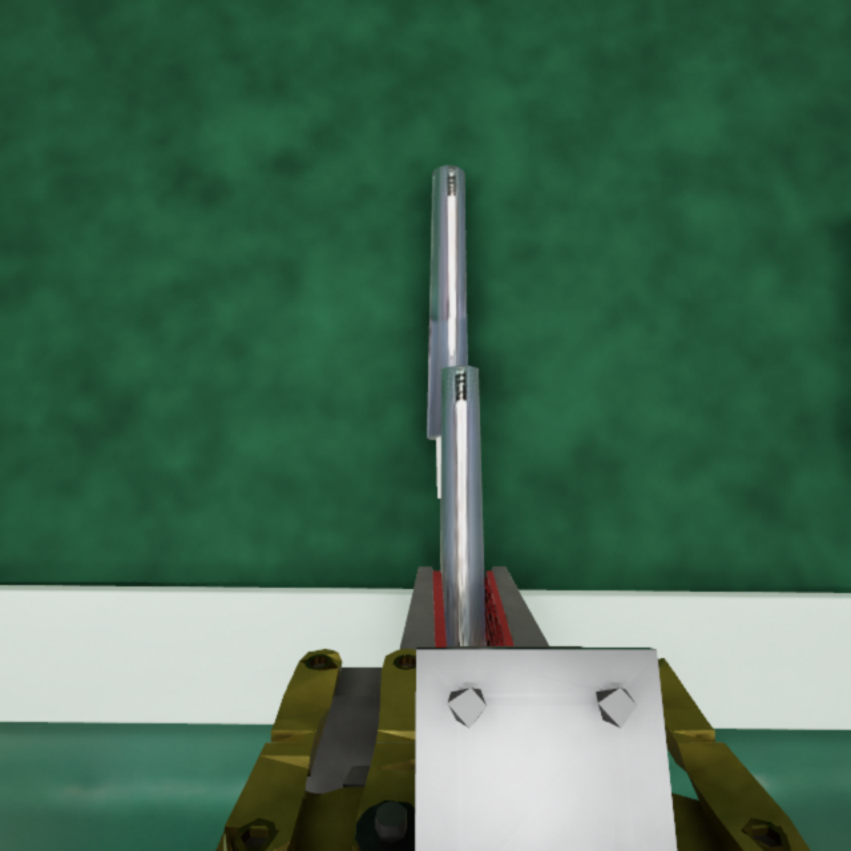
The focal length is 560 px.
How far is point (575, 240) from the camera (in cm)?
23.6
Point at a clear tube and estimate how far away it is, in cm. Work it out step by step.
Location: (463, 483)
Endpoints: (440, 506), (482, 505)
Span in the image = √((482 − 440)² + (506 − 505)²) = 42 px
Physical span ≈ 1.4 cm
Depth = focal length × physical span ÷ span in the image = 560 × 1.4 ÷ 42 = 18.7 cm
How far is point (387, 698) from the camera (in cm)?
11.3
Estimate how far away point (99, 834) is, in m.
0.199
